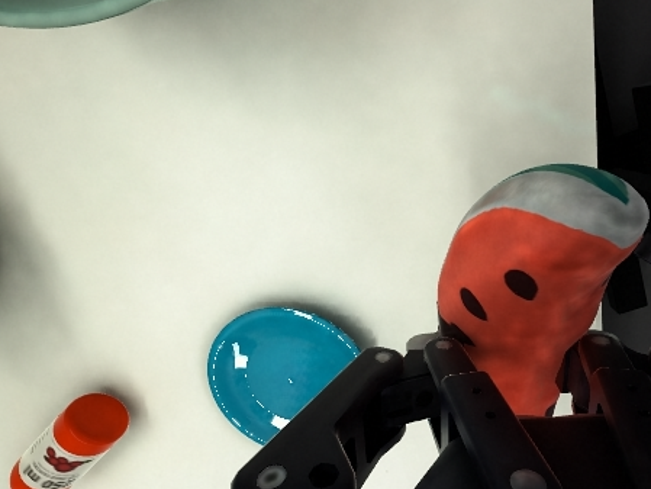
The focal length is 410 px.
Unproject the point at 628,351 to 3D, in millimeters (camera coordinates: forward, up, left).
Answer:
(109, -33, -93)

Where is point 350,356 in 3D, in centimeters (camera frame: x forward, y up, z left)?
(22.7, -6.3, -1.6)

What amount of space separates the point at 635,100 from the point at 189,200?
862mm

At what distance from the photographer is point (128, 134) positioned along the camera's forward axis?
23.3 centimetres

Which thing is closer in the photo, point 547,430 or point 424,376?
point 547,430

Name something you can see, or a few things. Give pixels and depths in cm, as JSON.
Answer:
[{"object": "watermelon slice toy", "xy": [585, 221], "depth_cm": 7.6}, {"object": "red sauce bottle", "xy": [52, 467], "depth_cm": 26.2}]

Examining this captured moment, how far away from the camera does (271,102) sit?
0.213 meters

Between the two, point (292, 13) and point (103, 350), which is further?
point (103, 350)

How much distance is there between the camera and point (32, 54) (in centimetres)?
23.2

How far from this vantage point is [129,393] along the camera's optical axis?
0.923 ft

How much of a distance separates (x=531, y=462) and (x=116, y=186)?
235 millimetres

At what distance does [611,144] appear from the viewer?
0.752 meters

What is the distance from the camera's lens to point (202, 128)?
0.224 meters

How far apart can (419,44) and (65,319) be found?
0.248 metres

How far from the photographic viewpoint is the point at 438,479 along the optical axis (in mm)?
75

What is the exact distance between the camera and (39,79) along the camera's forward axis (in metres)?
0.235

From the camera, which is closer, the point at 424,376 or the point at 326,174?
the point at 424,376

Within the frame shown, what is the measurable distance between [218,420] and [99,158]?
16.4 cm
